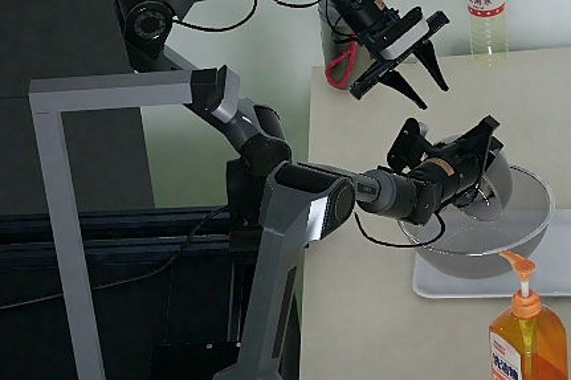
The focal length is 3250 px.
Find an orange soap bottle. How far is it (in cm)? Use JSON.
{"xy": [534, 340], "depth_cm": 401.3}
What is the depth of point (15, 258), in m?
4.525
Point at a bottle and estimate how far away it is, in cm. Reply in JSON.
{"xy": [481, 41], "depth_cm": 482.9}
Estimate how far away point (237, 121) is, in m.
4.404
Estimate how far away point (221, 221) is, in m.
4.575
